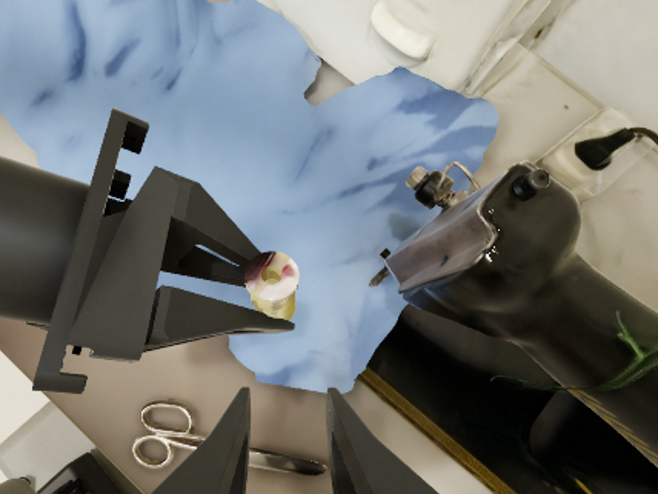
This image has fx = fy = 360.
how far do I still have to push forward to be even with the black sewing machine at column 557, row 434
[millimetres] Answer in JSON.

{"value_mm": 120}

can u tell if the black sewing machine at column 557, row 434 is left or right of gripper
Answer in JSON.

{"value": "right"}

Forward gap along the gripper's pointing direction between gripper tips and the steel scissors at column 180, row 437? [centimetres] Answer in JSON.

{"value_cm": 13}

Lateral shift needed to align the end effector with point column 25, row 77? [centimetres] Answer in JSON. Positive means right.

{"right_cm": -24}

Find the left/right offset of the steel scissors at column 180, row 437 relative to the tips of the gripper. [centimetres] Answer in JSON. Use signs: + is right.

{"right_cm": -9}

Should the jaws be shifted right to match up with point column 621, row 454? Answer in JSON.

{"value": true}

